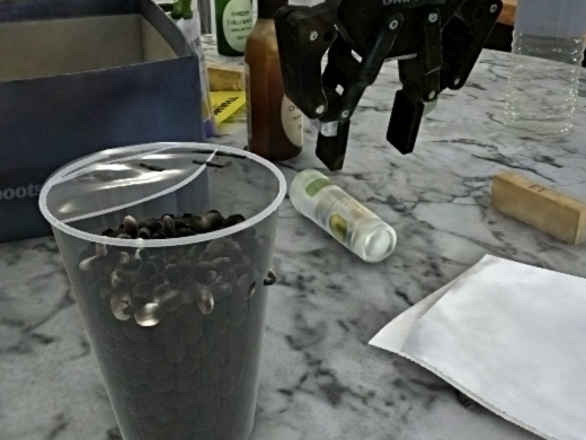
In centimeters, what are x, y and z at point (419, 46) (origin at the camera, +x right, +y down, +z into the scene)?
(7.2, -9.9, 42.2)

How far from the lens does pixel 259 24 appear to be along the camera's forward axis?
591mm

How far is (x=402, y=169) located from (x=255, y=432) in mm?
328

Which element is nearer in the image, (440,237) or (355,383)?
(355,383)

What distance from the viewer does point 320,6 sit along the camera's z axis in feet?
1.26

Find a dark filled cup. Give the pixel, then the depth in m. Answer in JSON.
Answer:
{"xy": [194, 309], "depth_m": 0.270}

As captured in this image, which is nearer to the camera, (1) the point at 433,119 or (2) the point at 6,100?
(2) the point at 6,100

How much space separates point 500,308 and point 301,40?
0.19 metres

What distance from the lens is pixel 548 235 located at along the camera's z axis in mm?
512

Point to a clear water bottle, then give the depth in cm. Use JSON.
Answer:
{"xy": [544, 97], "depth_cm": 65.6}

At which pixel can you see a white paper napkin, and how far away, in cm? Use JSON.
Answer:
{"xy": [569, 362], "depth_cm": 37.9}

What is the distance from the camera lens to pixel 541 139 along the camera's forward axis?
678mm

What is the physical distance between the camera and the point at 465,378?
358mm

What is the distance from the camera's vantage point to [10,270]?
47.2cm

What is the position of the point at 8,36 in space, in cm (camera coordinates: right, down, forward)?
(-27.2, -17.5, 69.6)

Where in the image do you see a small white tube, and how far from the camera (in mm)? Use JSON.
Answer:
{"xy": [360, 236], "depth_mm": 468}

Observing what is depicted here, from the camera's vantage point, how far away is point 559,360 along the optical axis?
38.0 centimetres

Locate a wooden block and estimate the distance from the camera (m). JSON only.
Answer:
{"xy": [541, 210], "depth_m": 0.512}

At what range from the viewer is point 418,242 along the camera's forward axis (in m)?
0.50

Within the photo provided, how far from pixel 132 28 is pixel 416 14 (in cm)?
40.4

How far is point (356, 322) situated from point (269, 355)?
0.06m

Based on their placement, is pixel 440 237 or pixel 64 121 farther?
pixel 440 237
